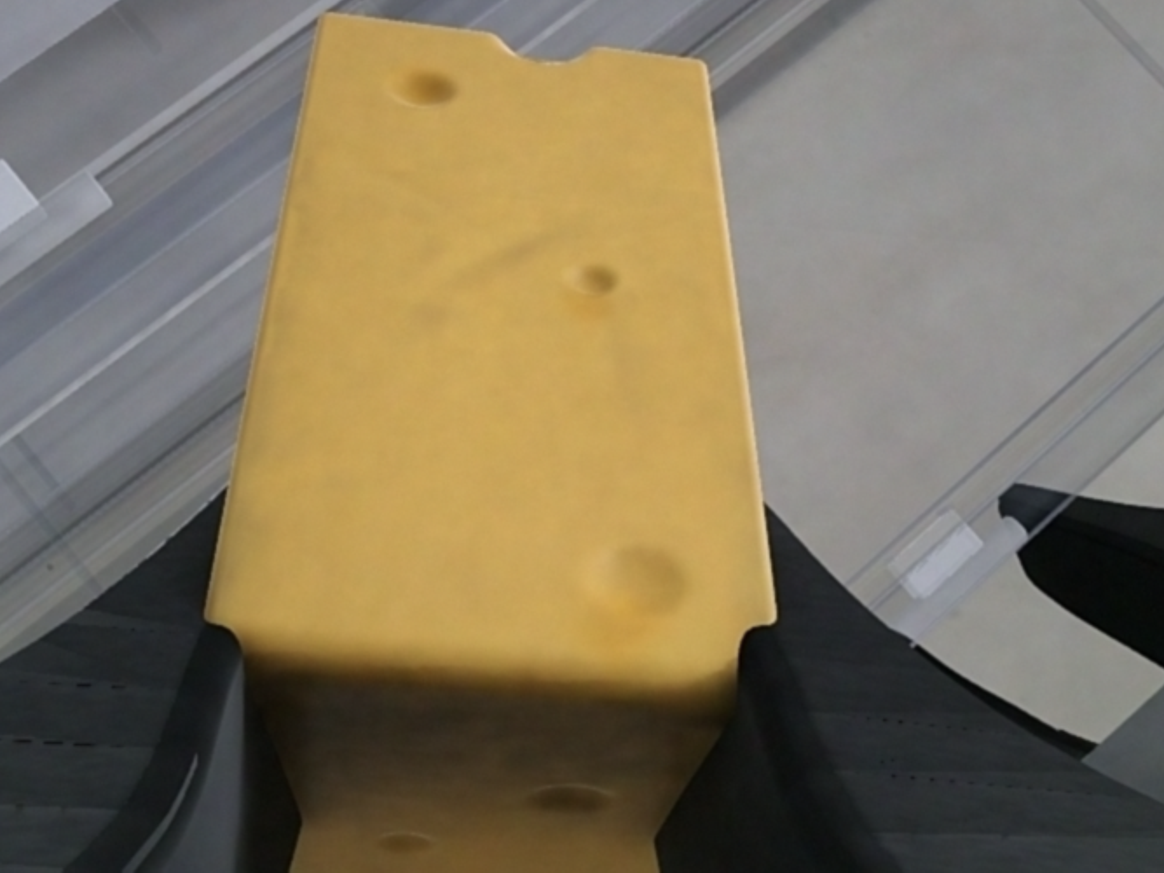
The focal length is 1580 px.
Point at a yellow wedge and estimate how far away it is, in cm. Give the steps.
Location: (424, 444)
Edges: (239, 433), (762, 500)
Apparent size = √((762 - 239)² + (500 - 433)²) = 527 px
Real size ≈ 3.3 cm
Distance = focal length · real size / apparent size = 1580 · 3.3 / 527 = 9.9 cm
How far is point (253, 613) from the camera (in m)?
0.089
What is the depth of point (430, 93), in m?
0.133
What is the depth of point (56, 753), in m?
0.071
